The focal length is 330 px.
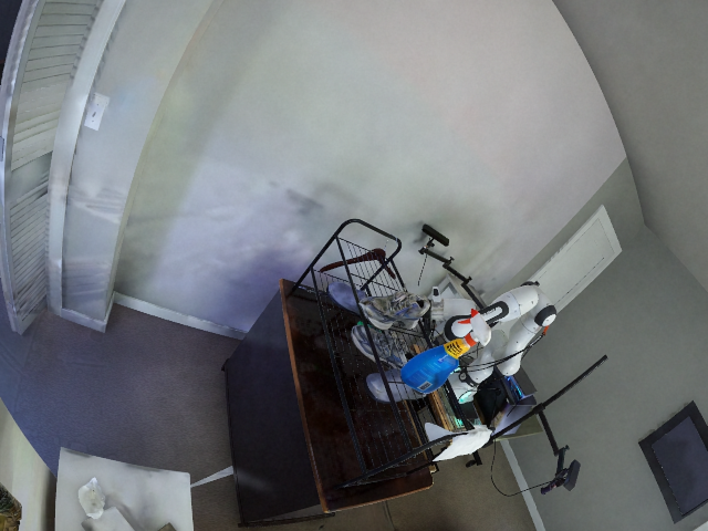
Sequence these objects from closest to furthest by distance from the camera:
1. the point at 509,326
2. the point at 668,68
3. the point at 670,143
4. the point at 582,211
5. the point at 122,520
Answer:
the point at 122,520, the point at 668,68, the point at 670,143, the point at 582,211, the point at 509,326

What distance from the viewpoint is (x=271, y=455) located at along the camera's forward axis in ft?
3.416

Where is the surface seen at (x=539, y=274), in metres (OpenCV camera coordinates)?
(1.430, 0.073, 2.254)

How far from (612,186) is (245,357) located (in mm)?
2611

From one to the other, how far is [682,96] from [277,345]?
1940 millimetres

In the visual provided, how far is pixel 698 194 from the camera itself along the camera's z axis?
1.037m

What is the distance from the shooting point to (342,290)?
3.914ft

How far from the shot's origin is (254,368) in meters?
1.335

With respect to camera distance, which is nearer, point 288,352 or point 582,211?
point 288,352

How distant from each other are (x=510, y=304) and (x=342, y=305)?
24.90 inches

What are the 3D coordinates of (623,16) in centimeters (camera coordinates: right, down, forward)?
(97.5, -90.3, 64.4)

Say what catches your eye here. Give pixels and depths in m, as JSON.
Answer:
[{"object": "white cloth", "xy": [466, 446], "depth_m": 0.676}, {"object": "crumpled tissue", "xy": [92, 493], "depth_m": 0.429}, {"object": "black shoe rack", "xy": [410, 453], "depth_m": 0.647}, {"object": "blue spray bottle", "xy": [429, 372], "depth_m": 0.810}, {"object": "sneaker", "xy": [406, 309], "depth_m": 0.951}]

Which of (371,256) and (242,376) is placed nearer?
(371,256)

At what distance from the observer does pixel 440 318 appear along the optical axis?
1204 mm

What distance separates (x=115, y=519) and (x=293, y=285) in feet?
3.562

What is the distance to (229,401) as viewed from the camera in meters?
1.481

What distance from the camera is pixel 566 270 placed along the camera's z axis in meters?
2.354

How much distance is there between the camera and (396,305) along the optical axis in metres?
0.950
